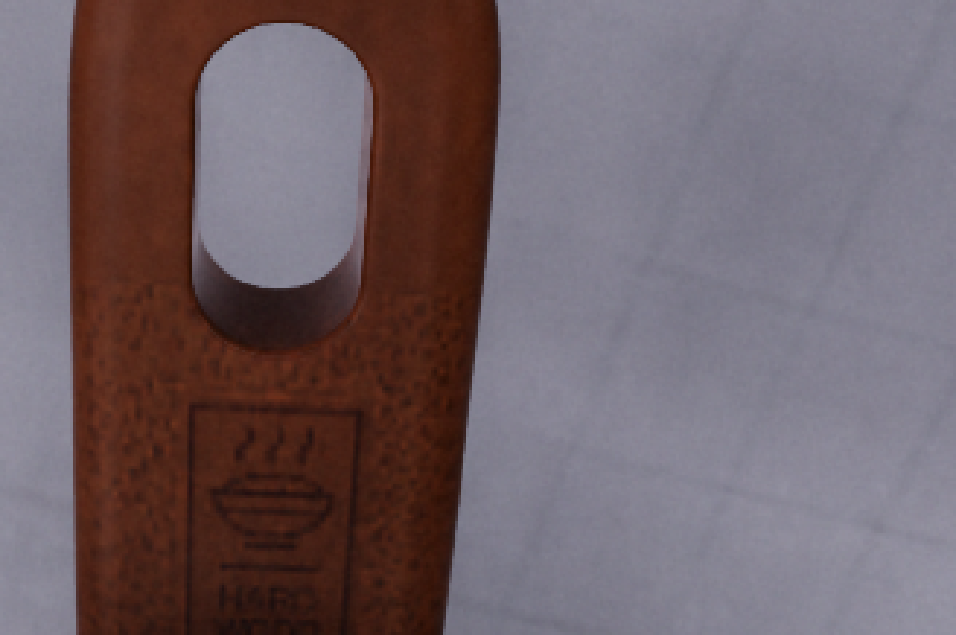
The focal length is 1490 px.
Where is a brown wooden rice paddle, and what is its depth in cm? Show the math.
Location: (292, 484)
Edges: (72, 394), (472, 394)
Size in pixels = 472 - 72 = 400 px
Physical size ≈ 2.5 cm
Distance from the camera = focal length × physical size / size in pixels = 1490 × 2.5 / 400 = 9.3 cm
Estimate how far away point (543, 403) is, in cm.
17.0
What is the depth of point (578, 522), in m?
0.176
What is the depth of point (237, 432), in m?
0.092
